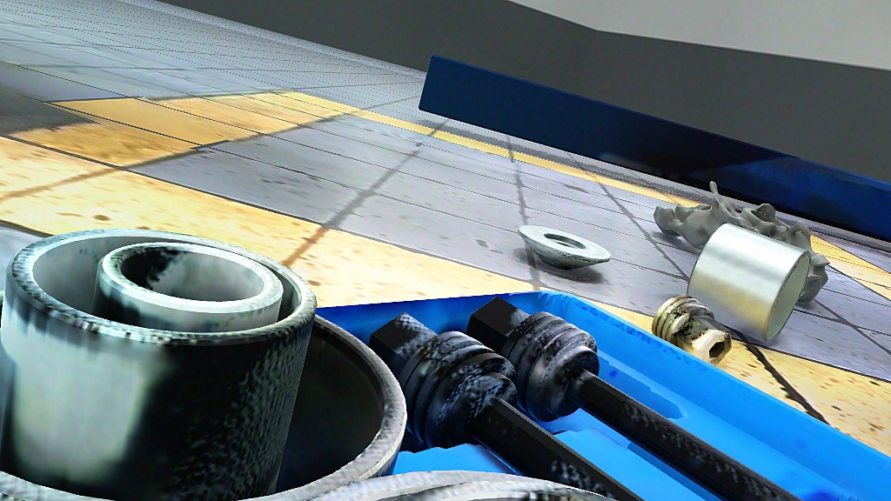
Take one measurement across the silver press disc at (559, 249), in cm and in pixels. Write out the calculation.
Actual size: about 6.4 cm
Edge pixels: (522, 238), (602, 262)
Apparent size = sqrt((602 - 522)^2 + (262 - 238)^2) = 84 px
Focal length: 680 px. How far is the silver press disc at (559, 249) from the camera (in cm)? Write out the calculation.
Depth = focal length * actual size / apparent size = 680 * 6.4 / 84 = 51.8 cm
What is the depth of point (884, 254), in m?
1.34
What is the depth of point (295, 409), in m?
0.15
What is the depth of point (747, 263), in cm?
47.1
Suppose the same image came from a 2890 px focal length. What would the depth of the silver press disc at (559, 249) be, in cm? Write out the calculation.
Depth = focal length * actual size / apparent size = 2890 * 6.4 / 84 = 220.2 cm
